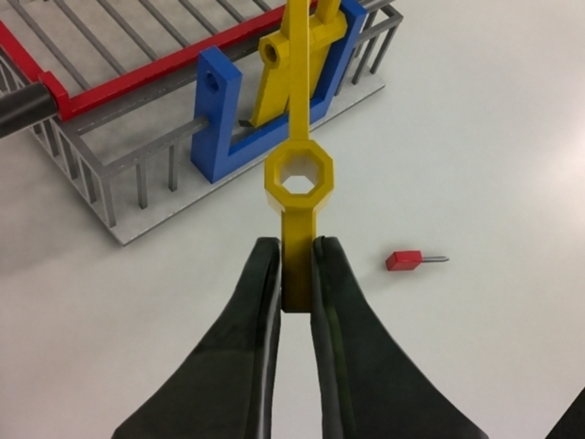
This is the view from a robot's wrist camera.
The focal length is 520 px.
distance the point at (174, 148) to the linchpin near (399, 263) (cm) ... 14.9
proximity winner the point at (412, 93) vs the linchpin near (399, 263) ... linchpin near (399, 263)
real distance the point at (326, 307) to the point at (412, 93) (cm) ... 34.0
the point at (326, 307) depth value (cm) ... 10.8
